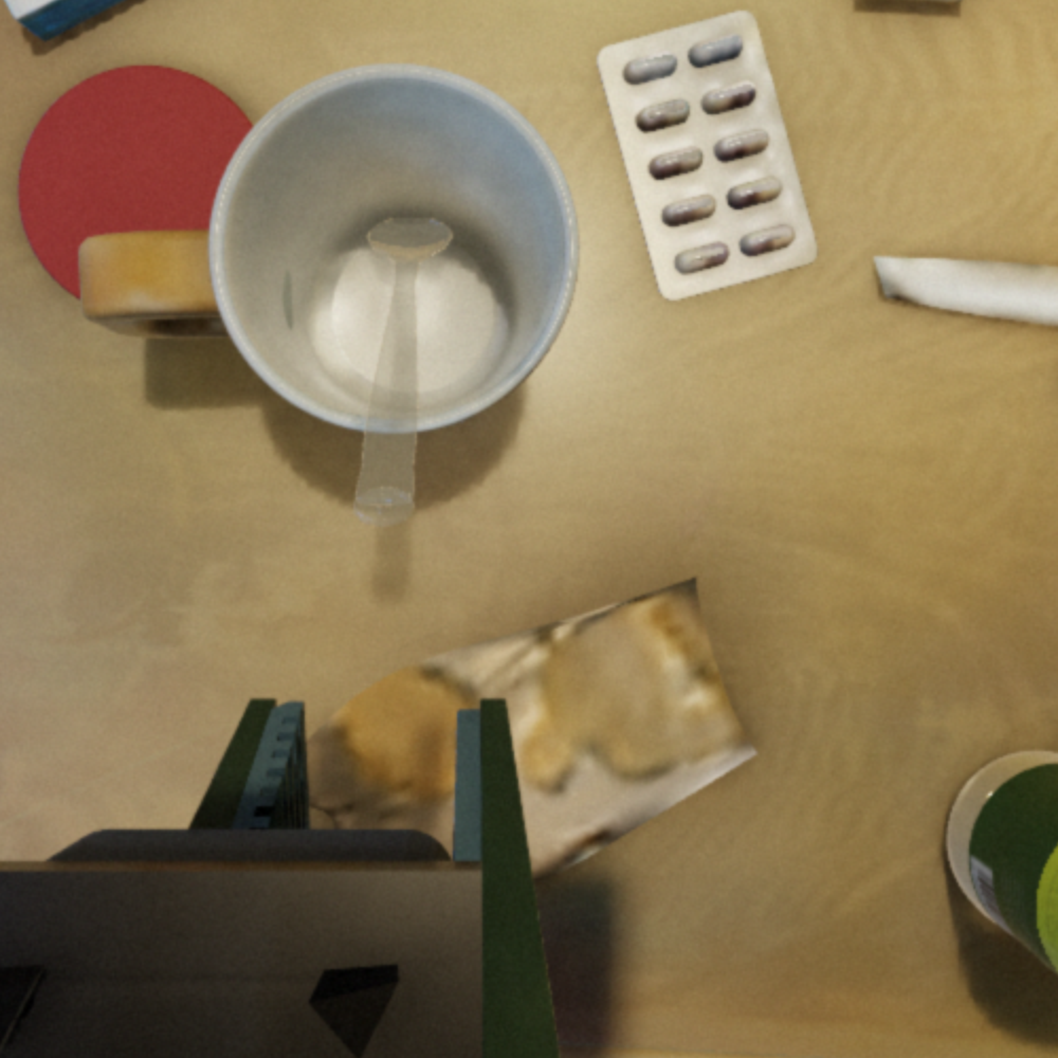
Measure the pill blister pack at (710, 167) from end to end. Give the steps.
Physical size ≈ 9.3 cm
Edge pixels: (672, 27), (742, 283)
Size in the image = √((742 − 672)² + (283 − 27)²) = 265 px
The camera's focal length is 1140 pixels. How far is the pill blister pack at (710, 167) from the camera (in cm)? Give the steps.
Depth = focal length × physical size / size in the image = 1140 × 9.3 / 265 = 40.0 cm
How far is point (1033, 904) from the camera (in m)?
0.34
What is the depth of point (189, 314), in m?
0.29
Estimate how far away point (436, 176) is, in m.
0.35
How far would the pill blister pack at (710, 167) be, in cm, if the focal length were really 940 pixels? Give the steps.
Depth = focal length × physical size / size in the image = 940 × 9.3 / 265 = 33.0 cm
